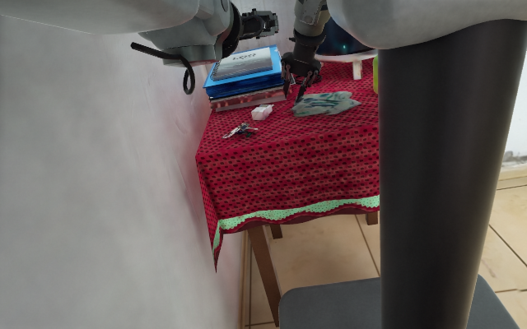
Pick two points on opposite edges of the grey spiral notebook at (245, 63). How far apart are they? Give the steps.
True size: about 17.2 cm
Edges: (212, 70), (270, 58)
Size in pixels = sqrt((270 - 212)^2 + (70 - 58)^2) = 59 px
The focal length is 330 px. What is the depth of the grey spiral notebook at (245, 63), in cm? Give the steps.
Depth = focal length * true size / size in pixels = 330 * 17.2 / 59 = 96.2 cm
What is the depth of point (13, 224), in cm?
29.5
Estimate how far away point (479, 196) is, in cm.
34.7
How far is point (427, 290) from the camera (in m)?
0.430
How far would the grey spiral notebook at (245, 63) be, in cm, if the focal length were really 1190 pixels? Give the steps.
Depth = focal length * true size / size in pixels = 1190 * 17.2 / 59 = 346.9 cm
